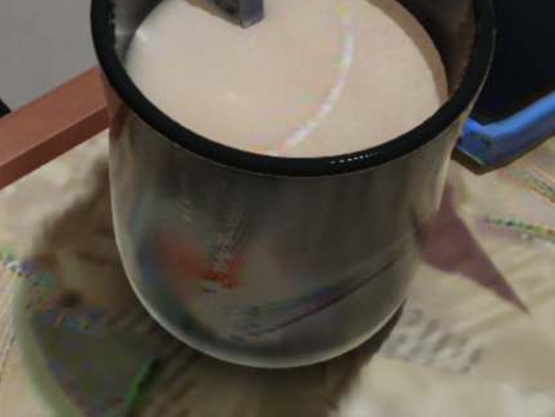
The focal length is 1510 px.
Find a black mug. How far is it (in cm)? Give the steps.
Position in the image: (350, 130)
Endpoints: (109, 137), (479, 93)
Size in the image = sqrt((479 - 109)^2 + (137 - 93)^2) = 373 px
Real size: about 7.8 cm
Distance from the camera = focal length * real size / size in the image = 1510 * 7.8 / 373 = 31.6 cm
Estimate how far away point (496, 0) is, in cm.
42.3
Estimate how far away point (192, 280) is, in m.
0.339
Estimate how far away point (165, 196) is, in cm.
32.1
